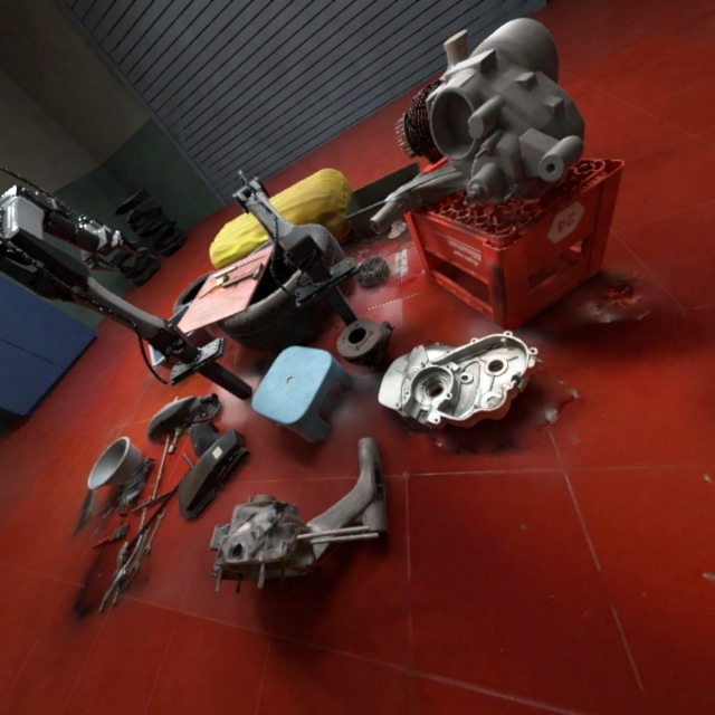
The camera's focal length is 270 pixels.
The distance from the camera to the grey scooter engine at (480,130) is 0.483 m.
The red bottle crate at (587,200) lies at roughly 0.537 m from the camera.
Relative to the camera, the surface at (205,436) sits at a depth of 0.943 m.
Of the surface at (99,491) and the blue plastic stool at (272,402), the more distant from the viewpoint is the surface at (99,491).
